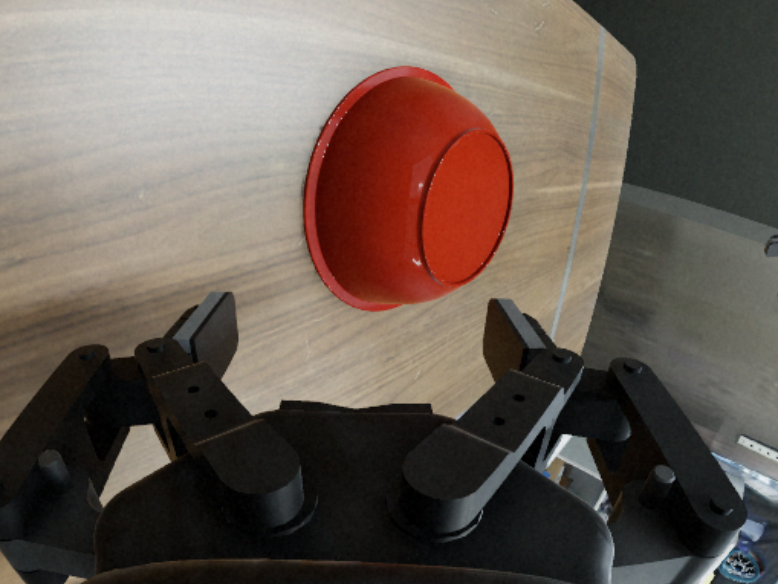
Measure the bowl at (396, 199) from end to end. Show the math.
Actual span ≈ 13.9 cm
Opposite edges: (381, 70), (429, 300)
Apparent span = sqrt((429 - 381)^2 + (300 - 70)^2) = 235 px
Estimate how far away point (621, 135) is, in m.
0.615
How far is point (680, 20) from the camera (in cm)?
127.1
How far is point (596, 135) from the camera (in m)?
0.527
